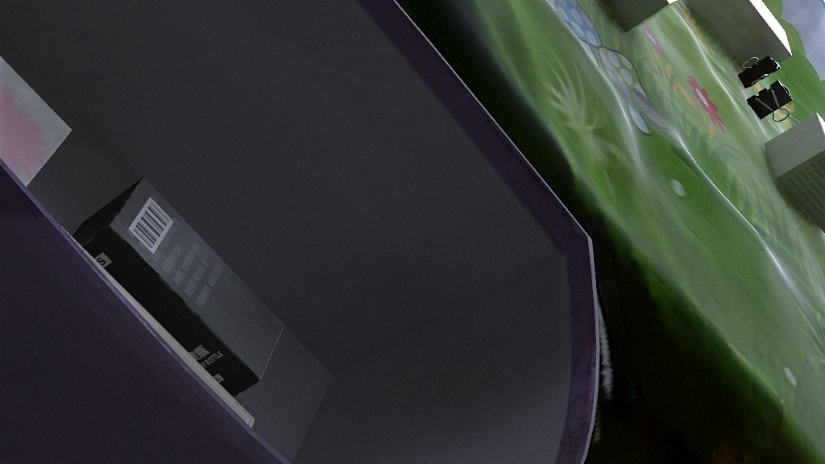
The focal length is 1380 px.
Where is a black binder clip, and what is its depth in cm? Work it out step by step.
Position in the image: (769, 64)
Endpoints: (740, 78), (772, 58)
Span in pixels = √((772 − 740)² + (78 − 58)²) = 38 px
Physical span ≈ 2.6 cm
Depth = focal length × physical span ÷ span in pixels = 1380 × 2.6 ÷ 38 = 94.4 cm
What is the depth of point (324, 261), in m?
0.586
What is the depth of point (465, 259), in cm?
57.5
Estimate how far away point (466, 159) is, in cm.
55.6
